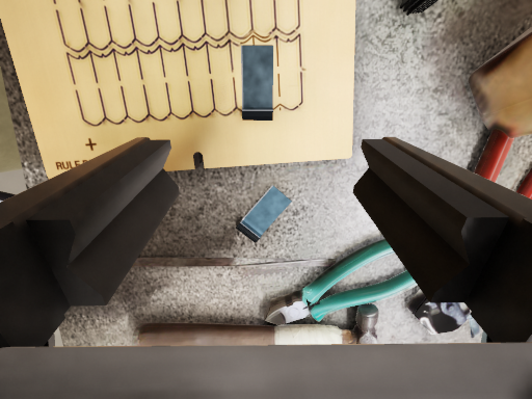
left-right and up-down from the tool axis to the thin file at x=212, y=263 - Left: 5.2 cm, down: 13.7 cm
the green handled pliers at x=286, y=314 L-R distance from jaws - Right: 2.1 cm
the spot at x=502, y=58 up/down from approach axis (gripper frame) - Up: 3.8 cm
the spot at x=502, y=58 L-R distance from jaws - Right: 16.3 cm
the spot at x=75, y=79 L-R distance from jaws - Left: 14.2 cm
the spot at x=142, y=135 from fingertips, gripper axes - Left: 9.7 cm, down: 1.5 cm, forward: 10.2 cm
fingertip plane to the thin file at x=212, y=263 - 9.1 cm
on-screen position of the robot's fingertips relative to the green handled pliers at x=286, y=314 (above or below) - Above
